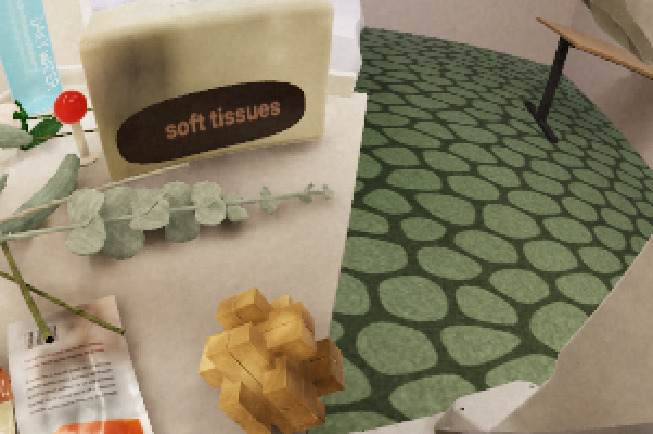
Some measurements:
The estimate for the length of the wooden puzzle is 0.067 meters.
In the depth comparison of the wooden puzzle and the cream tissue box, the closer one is the wooden puzzle.
